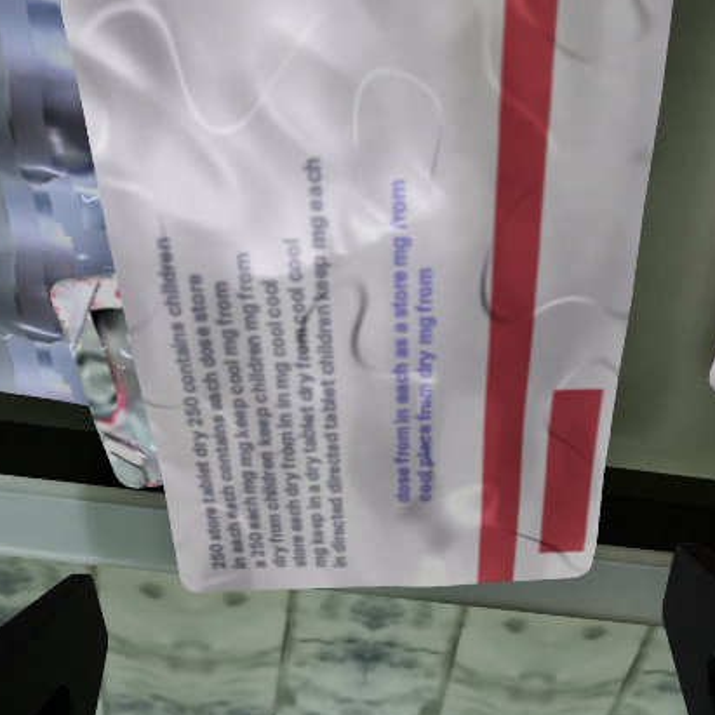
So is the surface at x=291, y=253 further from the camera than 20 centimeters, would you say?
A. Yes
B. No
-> B. No
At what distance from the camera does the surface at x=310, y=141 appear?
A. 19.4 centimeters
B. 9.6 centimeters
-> B. 9.6 centimeters
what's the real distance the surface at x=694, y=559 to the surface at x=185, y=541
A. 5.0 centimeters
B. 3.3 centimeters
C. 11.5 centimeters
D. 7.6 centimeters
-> D. 7.6 centimeters
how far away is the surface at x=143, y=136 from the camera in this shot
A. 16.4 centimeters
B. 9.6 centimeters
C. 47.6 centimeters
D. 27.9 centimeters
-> B. 9.6 centimeters
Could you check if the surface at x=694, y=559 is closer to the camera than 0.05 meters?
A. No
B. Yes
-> A. No
